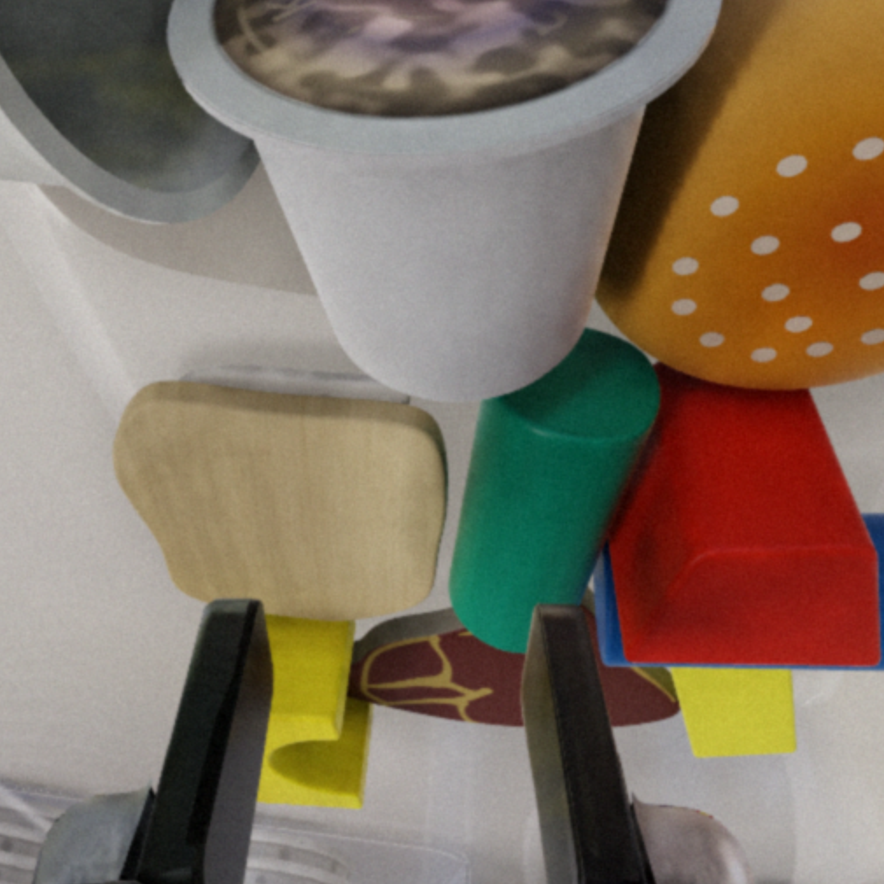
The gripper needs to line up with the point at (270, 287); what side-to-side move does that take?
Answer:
left by 2.0 cm
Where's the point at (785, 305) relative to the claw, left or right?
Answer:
right
